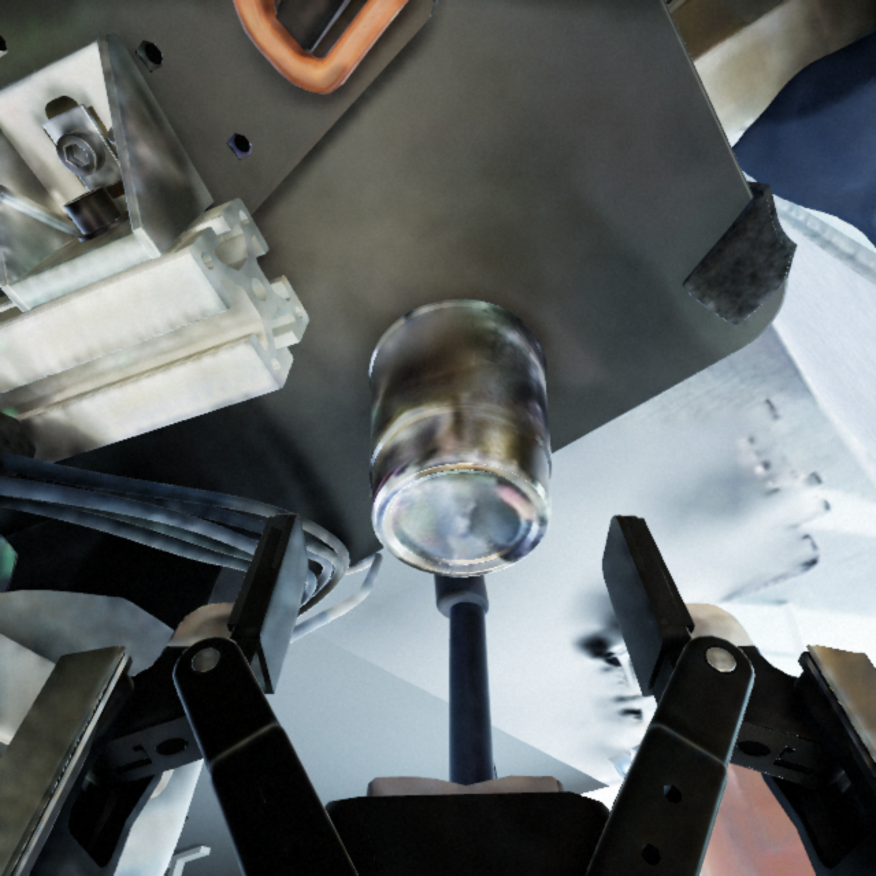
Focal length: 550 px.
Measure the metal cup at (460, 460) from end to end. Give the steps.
Actual span ≈ 8.7 cm
Edge pixels: (458, 299), (462, 576)
Span in pixels = sqrt((462 - 458)^2 + (576 - 299)^2) = 277 px
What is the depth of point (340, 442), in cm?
22.1
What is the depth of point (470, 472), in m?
0.14
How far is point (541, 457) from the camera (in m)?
0.15
